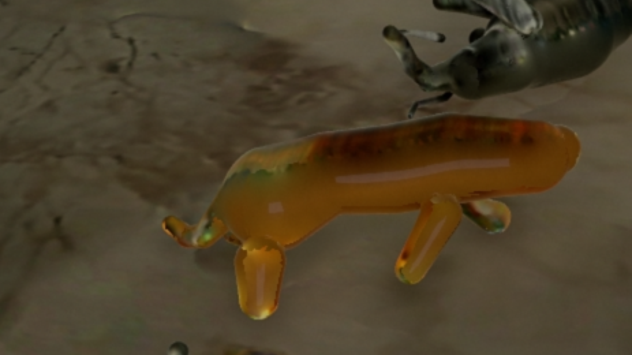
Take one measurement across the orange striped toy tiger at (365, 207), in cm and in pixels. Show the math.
True size ≈ 13.5 cm
Opposite edges: (194, 248), (580, 158)
Size in pixels = sqrt((580 - 194)^2 + (248 - 158)^2) = 396 px
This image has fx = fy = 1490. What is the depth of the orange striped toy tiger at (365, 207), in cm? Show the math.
Depth = focal length * true size / size in pixels = 1490 * 13.5 / 396 = 50.8 cm
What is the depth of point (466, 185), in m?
0.50
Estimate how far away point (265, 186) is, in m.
0.49
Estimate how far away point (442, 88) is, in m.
0.60
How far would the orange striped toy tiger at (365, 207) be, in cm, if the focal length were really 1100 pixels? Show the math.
Depth = focal length * true size / size in pixels = 1100 * 13.5 / 396 = 37.5 cm
